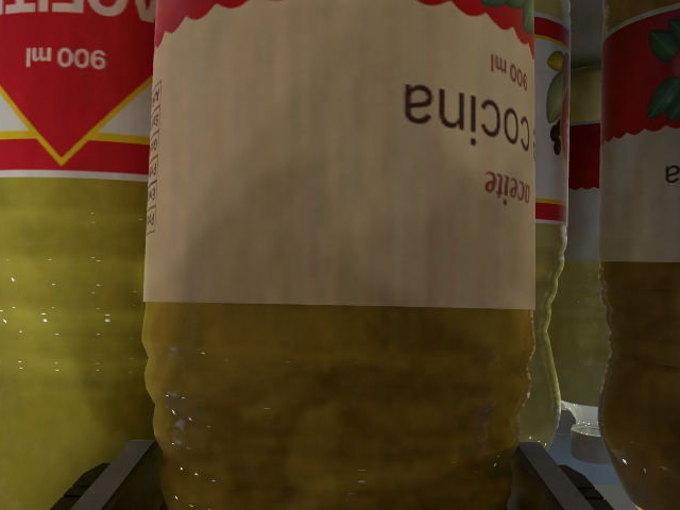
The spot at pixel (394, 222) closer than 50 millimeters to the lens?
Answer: No.
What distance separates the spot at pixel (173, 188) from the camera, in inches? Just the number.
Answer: 4.4
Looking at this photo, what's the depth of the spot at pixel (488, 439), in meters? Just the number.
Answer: 0.109
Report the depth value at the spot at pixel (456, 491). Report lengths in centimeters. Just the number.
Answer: 10.6
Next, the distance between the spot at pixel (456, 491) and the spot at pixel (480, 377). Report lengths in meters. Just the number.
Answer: 0.019
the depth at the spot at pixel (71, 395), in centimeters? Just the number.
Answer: 15.2
